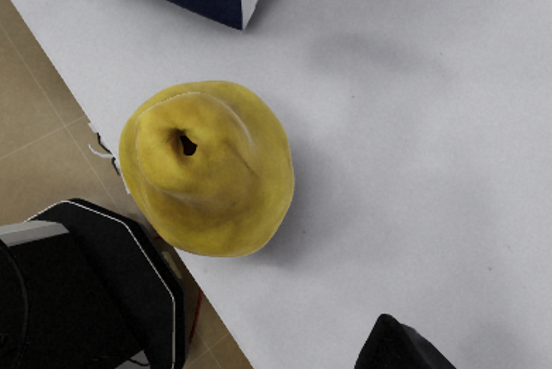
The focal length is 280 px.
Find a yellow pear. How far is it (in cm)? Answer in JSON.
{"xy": [233, 201], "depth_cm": 8.0}
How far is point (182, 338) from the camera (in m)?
0.710
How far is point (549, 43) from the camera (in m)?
0.204
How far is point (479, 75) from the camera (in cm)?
18.8
